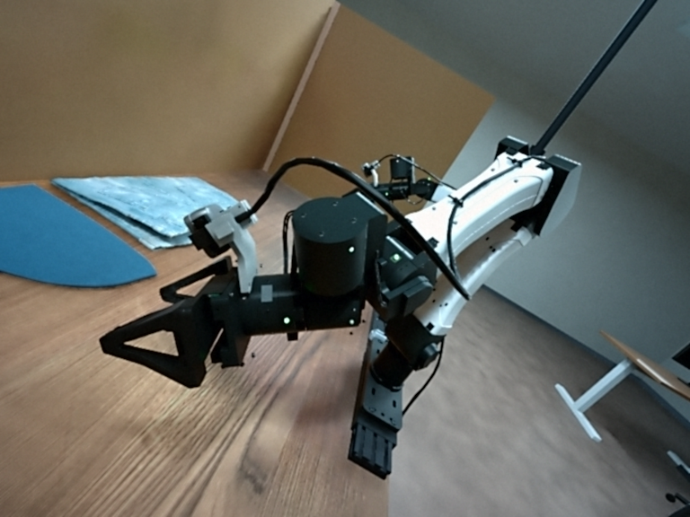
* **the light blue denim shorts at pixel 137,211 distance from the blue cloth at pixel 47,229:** 14.6 centimeters
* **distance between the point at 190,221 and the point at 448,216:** 24.6 centimeters
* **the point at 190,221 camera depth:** 24.5 centimeters
